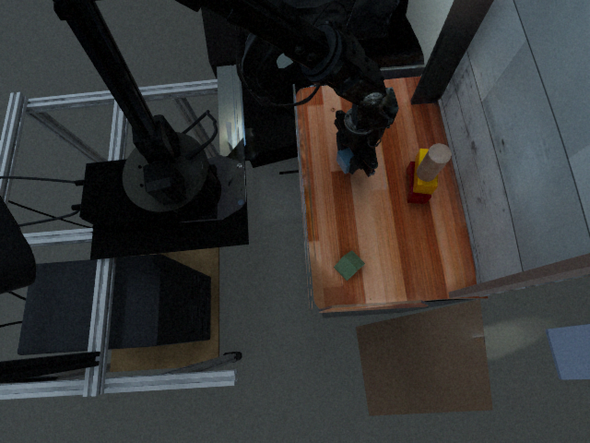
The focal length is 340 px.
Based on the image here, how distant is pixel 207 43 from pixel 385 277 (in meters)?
0.611

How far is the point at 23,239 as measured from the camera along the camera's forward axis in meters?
0.172

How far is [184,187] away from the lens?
0.443 meters

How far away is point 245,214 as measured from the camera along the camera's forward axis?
0.543 m

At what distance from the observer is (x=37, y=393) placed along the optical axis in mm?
516

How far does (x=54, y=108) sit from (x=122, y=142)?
200mm

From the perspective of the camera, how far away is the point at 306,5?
2.180 feet

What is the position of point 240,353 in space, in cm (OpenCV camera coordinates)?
(-15.7, 37.5, 98.4)

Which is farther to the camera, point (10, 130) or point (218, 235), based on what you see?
point (10, 130)

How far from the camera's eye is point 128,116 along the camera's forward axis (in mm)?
341

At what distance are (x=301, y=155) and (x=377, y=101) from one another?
23.9cm

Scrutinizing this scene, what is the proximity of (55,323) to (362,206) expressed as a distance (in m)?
0.568

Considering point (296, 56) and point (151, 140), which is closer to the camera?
point (296, 56)

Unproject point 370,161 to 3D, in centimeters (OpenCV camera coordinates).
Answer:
(10.2, -8.0, 46.5)

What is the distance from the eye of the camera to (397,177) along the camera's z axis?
0.567 metres

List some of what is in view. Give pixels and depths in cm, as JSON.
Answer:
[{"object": "green wedge block", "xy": [344, 264], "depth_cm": 51.8}, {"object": "red arch block", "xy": [424, 200], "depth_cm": 53.6}, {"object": "beige cylinder", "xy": [431, 162], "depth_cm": 45.0}]

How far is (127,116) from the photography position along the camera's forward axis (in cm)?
34.1

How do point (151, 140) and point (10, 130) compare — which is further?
point (10, 130)
